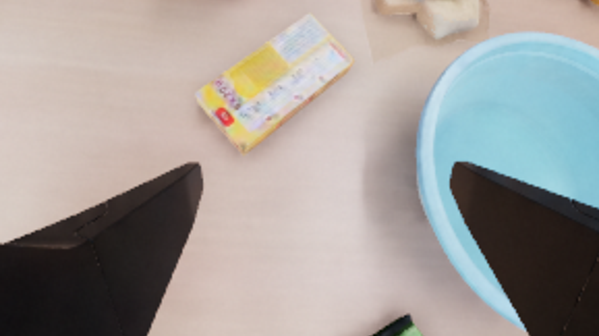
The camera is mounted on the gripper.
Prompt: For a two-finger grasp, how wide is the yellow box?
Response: Roughly 7.6cm.

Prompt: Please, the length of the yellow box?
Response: Roughly 15.2cm.

